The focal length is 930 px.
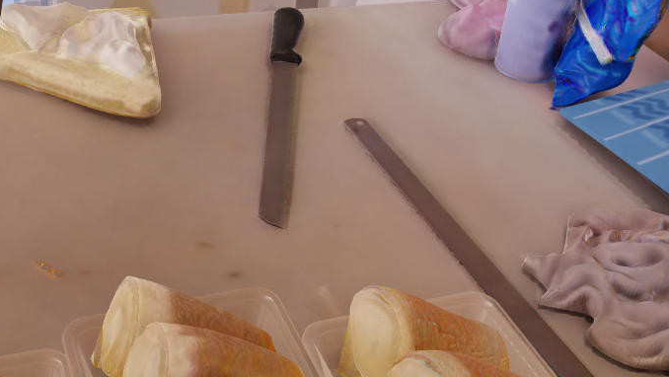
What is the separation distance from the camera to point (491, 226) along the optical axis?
708mm

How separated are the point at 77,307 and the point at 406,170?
29.4 centimetres

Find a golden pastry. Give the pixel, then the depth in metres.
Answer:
(99,49), 0.810 metres

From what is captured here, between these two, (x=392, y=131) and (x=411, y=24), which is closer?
(x=392, y=131)

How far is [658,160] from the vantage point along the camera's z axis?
30.15 inches

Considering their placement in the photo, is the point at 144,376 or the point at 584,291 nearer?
the point at 144,376

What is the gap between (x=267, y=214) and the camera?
27.02 inches

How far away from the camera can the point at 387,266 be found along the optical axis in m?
0.653

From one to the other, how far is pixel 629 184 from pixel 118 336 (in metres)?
0.466

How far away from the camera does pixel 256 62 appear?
89.7 cm

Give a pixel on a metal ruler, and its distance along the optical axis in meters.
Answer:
[418,197], 0.726 meters

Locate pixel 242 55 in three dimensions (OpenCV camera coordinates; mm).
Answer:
(-89, -129, 906)

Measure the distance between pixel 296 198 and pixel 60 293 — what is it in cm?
19.7

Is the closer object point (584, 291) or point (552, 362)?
point (552, 362)

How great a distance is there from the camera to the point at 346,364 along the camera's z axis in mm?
555

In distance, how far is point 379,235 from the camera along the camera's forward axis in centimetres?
68.3

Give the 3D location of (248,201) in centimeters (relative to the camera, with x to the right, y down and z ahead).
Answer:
(-6.5, 1.0, 70.2)

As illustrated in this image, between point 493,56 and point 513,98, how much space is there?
0.078 meters

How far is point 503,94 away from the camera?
895 millimetres
